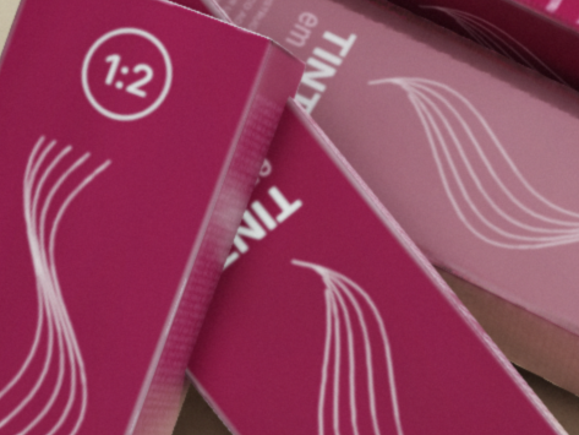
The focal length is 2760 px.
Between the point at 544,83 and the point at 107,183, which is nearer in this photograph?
the point at 107,183

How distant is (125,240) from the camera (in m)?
0.50

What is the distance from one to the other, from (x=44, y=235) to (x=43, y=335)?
0.02 metres

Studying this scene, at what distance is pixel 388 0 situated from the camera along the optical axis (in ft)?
1.87

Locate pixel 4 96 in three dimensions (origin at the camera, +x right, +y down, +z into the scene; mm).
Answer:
(-52, -22, 507)

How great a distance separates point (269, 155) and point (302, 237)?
0.055 ft

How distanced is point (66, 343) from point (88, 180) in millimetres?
30

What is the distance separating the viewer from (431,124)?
0.56 metres

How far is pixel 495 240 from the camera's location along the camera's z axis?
545 mm

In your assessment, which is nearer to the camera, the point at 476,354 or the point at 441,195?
the point at 476,354

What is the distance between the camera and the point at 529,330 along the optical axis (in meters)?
0.55

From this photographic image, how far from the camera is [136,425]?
0.50 meters

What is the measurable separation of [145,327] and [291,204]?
1.58 inches

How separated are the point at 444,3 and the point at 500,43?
14 millimetres

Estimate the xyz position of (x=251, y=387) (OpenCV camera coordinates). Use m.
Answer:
(-0.007, 0.032, 0.516)

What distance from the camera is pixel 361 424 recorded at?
51.2 cm

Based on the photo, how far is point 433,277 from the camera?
513 millimetres

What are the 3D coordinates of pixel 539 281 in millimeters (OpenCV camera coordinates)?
(49, 13, 541)

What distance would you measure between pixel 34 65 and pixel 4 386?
0.192 feet

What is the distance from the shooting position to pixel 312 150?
51.9 cm
